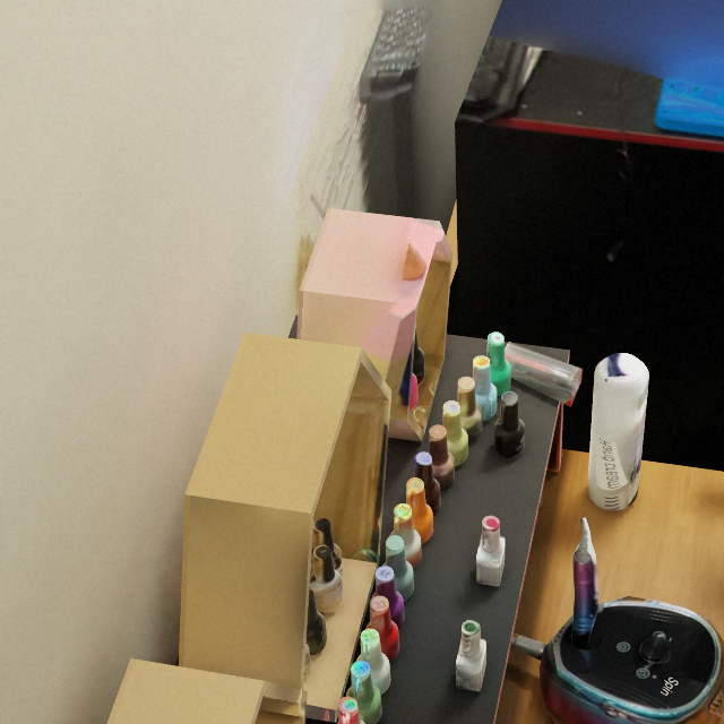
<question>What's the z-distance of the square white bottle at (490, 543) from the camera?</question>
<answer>5.4 feet</answer>
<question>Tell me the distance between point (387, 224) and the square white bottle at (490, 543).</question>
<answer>1.0 feet</answer>
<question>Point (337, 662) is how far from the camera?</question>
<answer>5.3 feet</answer>
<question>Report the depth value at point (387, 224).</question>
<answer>5.7 feet</answer>
